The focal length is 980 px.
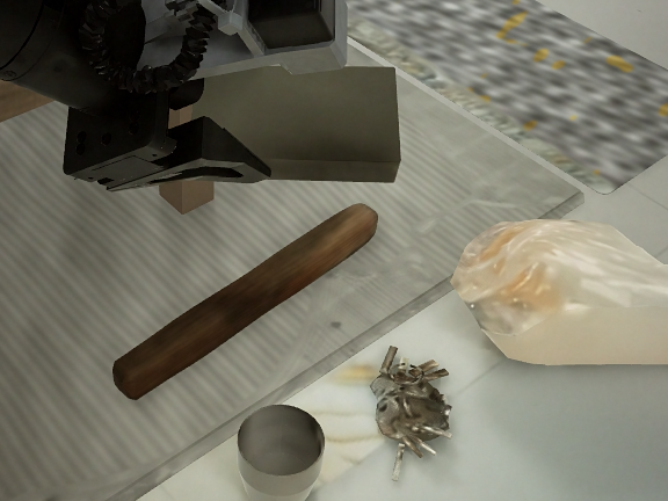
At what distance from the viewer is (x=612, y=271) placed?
83.7 cm

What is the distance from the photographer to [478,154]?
1064 millimetres

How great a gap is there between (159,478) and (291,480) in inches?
4.46

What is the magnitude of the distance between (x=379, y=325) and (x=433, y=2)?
1.928 ft

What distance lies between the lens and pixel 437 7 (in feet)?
4.252

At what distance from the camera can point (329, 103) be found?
19.83 inches

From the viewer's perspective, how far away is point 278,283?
0.855 meters

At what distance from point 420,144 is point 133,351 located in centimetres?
43.1

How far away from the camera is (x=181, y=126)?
444 mm

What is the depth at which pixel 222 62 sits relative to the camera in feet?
1.336

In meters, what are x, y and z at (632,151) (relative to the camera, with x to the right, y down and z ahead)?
(0.329, -0.109, 1.098)

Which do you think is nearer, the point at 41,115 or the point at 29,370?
the point at 29,370

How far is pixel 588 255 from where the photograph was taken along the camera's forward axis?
33.05 inches

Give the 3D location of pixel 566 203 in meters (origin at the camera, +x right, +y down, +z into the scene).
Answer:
(0.239, -0.048, 1.023)

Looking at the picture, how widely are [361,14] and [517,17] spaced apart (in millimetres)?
206

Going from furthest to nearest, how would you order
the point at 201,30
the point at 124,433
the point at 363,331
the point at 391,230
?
the point at 391,230, the point at 363,331, the point at 124,433, the point at 201,30

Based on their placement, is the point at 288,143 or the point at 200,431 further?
the point at 200,431
